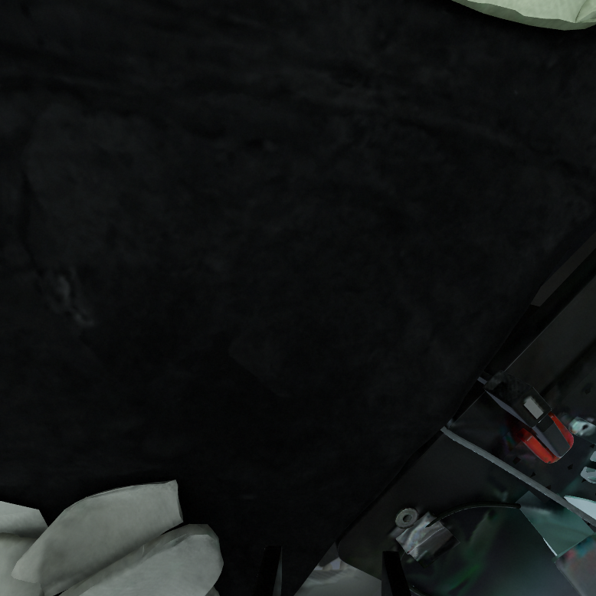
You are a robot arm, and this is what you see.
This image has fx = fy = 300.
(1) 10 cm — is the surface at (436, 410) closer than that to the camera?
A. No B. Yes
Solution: A
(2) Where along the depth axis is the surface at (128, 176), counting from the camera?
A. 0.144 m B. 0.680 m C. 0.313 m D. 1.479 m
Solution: A
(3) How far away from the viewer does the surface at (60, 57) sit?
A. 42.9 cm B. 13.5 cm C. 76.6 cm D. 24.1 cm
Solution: B
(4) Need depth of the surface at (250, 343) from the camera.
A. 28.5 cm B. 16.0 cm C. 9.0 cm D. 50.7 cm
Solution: B
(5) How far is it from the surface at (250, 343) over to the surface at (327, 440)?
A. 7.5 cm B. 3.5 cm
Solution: A
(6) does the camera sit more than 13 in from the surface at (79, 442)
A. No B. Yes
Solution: A
